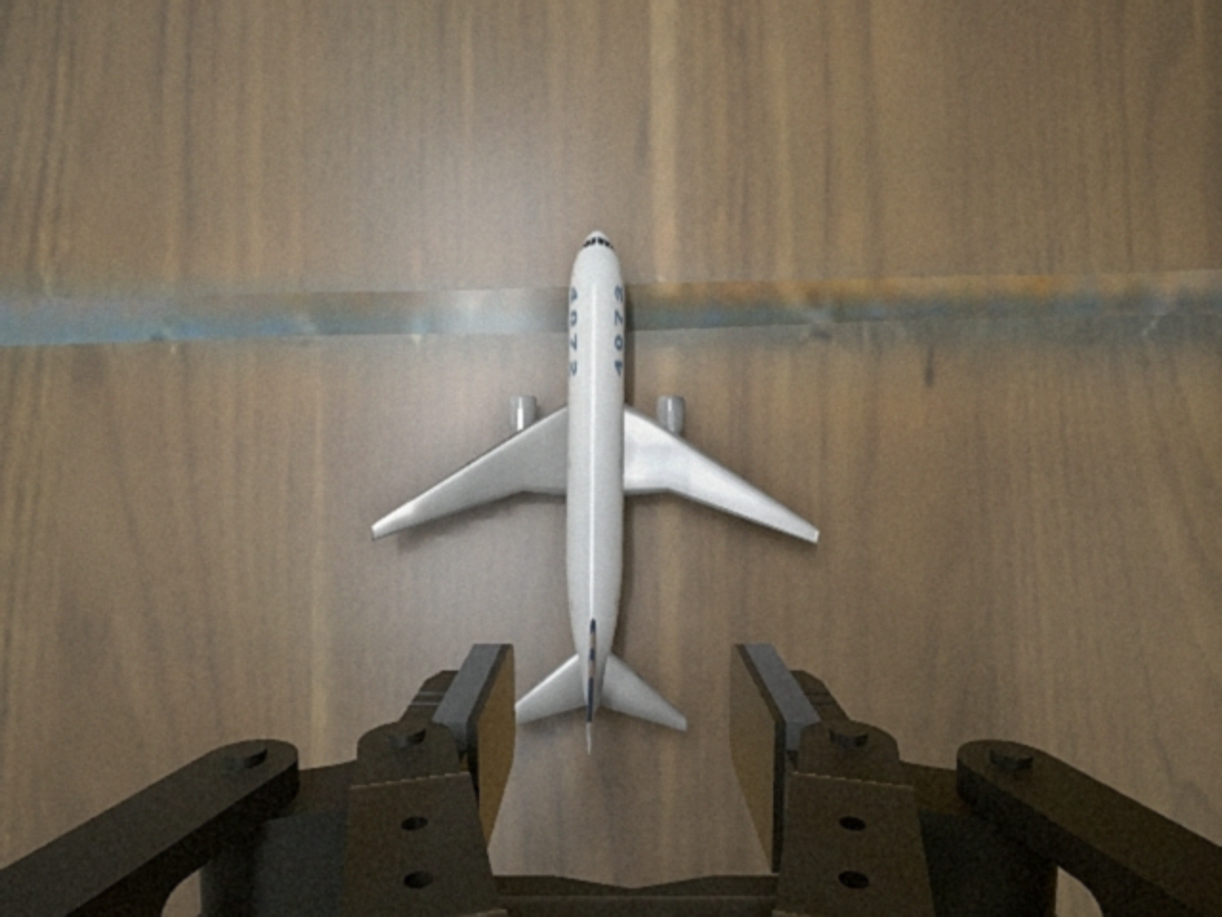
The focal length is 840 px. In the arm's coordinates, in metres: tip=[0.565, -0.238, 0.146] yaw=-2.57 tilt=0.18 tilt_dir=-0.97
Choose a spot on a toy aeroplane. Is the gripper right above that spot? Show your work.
Toy aeroplane: at (596, 447)
Spot straight below the gripper: (619, 629)
Error right in the picture ≈ -0.007 m
Error up in the picture ≈ 0.053 m
Picture right, in the arm's axes = (cos(yaw), sin(yaw)) = (cos(-2.57), sin(-2.57)) = (-0.841, -0.541)
Picture up, in the arm's axes = (-sin(yaw), cos(yaw)) = (0.541, -0.841)
Move = error right × picture right + error up × picture up = -0.007 × (-0.841, -0.541) + 0.053 × (0.541, -0.841) = (0.035, -0.041) m
Target = tip + move = (0.565, -0.238) + (0.035, -0.041) = (0.600, -0.279) m
Length of the move = √(0.035² + (-0.041)²) = 0.054 m
Lined up (within 0.02 m)? 0.054 ≥ 0.02, so no
